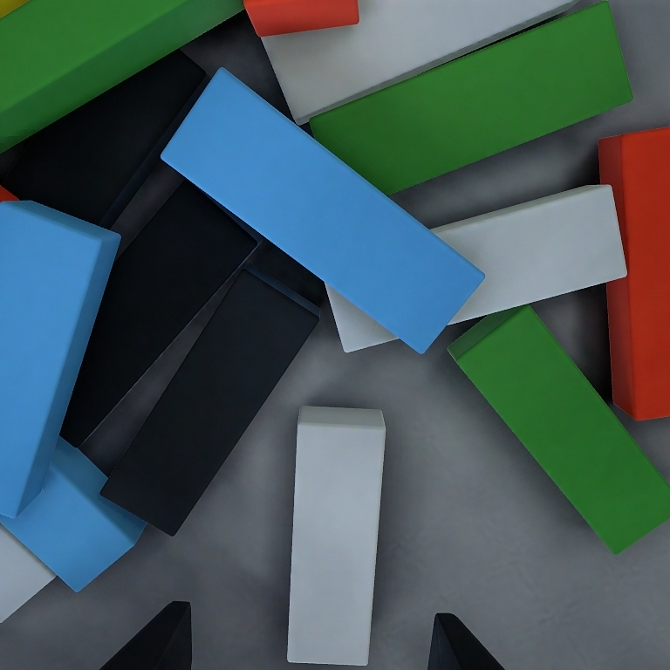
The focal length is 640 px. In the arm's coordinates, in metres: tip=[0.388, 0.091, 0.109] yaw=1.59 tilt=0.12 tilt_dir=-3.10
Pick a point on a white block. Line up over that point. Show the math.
White block: at (330, 470)
Spot straight below the gripper: (315, 562)
Offset right in the image ≈ 0.001 m
Offset up in the image ≈ 0.019 m
Image right, in the arm's axes = (cos(yaw), sin(yaw)) = (cos(1.59), sin(1.59)) = (-0.019, 1.000)
Image up, in the arm's axes = (-sin(yaw), cos(yaw)) = (-1.000, -0.019)
Move = offset right × image right + offset up × image up = 0.001 × (-0.019, 1.000) + 0.019 × (-1.000, -0.019) = (-0.019, 0.001) m
New position = tip + move = (0.388, 0.091) + (-0.019, 0.001) = (0.369, 0.092) m
Distance to move = √((-0.019)² + 0.001²) = 0.019 m
Lined up already (within 0.02 m)? 0.019 < 0.02, so yes
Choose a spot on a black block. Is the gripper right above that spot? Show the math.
Black block: at (242, 359)
Spot straight below the gripper: (315, 562)
Offset right in the image ≈ -0.015 m
Offset up in the image ≈ 0.039 m
Image right, in the arm's axes = (cos(yaw), sin(yaw)) = (cos(1.59), sin(1.59)) = (-0.019, 1.000)
Image up, in the arm's axes = (-sin(yaw), cos(yaw)) = (-1.000, -0.019)
Move = offset right × image right + offset up × image up = -0.015 × (-0.019, 1.000) + 0.039 × (-1.000, -0.019) = (-0.039, -0.016) m
New position = tip + move = (0.388, 0.091) + (-0.039, -0.016) = (0.349, 0.075) m
Distance to move = √((-0.039)² + (-0.016)²) = 0.042 m
Lined up (within 0.02 m)? 0.042 ≥ 0.02, so no
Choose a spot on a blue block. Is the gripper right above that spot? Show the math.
Blue block: at (222, 157)
Spot straight below the gripper: (315, 562)
Offset right in the image ≈ -0.018 m
Offset up in the image ≈ 0.073 m
Image right, in the arm's axes = (cos(yaw), sin(yaw)) = (cos(1.59), sin(1.59)) = (-0.019, 1.000)
Image up, in the arm's axes = (-sin(yaw), cos(yaw)) = (-1.000, -0.019)
Move = offset right × image right + offset up × image up = -0.018 × (-0.019, 1.000) + 0.073 × (-1.000, -0.019) = (-0.073, -0.019) m
New position = tip + move = (0.388, 0.091) + (-0.073, -0.019) = (0.315, 0.072) m
Distance to move = √((-0.073)² + (-0.019)²) = 0.075 m
Lined up (within 0.02 m)? 0.075 ≥ 0.02, so no
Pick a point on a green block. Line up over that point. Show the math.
Green block: at (406, 126)
Spot straight below the gripper: (315, 562)
Offset right in the image ≈ 0.011 m
Offset up in the image ≈ 0.081 m
Image right, in the arm's axes = (cos(yaw), sin(yaw)) = (cos(1.59), sin(1.59)) = (-0.019, 1.000)
Image up, in the arm's axes = (-sin(yaw), cos(yaw)) = (-1.000, -0.019)
Move = offset right × image right + offset up × image up = 0.011 × (-0.019, 1.000) + 0.081 × (-1.000, -0.019) = (-0.081, 0.009) m
New position = tip + move = (0.388, 0.091) + (-0.081, 0.009) = (0.307, 0.100) m
Distance to move = √((-0.081)² + 0.009²) = 0.081 m
Lined up already (within 0.02 m)? 0.081 ≥ 0.02, so no
